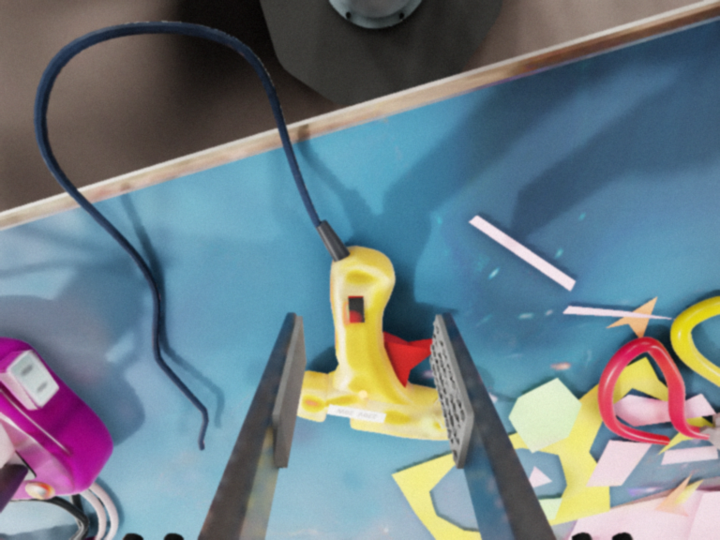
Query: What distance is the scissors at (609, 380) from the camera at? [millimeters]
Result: approximately 214 mm
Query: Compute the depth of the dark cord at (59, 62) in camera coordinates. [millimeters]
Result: approximately 133 mm
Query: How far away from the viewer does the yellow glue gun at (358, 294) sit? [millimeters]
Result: approximately 170 mm
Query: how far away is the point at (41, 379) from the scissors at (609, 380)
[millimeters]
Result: approximately 313 mm
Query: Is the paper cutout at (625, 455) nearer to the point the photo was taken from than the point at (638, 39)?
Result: no
